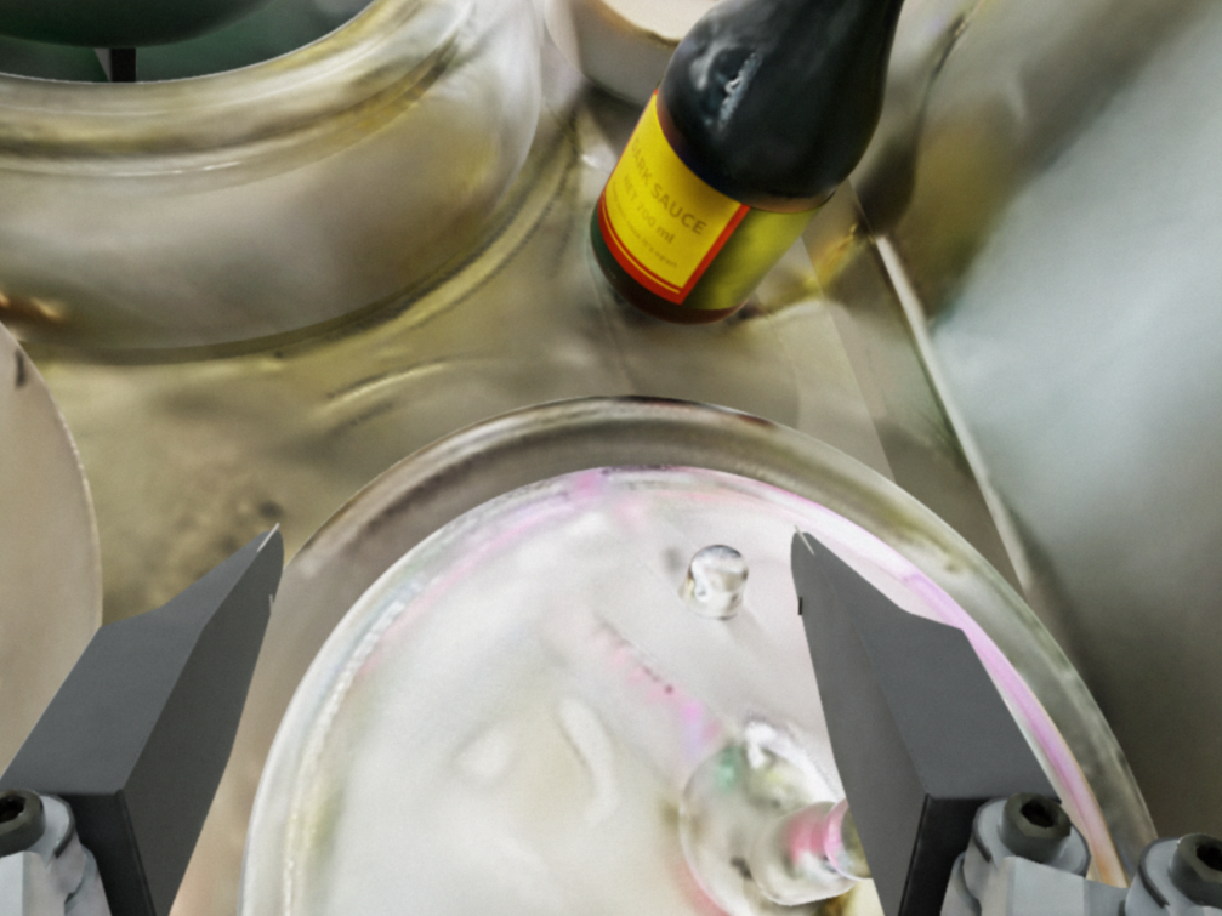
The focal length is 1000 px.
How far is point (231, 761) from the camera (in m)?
0.262
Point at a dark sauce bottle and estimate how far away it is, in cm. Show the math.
Location: (738, 154)
Endpoints: (668, 65), (857, 163)
Size in the image = sqrt((857 - 668)^2 + (163 - 65)^2) = 213 px
True size ≈ 8.6 cm
Depth = focal length * true size / size in the image = 1000 * 8.6 / 213 = 40.4 cm
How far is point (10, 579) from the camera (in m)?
0.236
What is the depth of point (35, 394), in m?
0.241
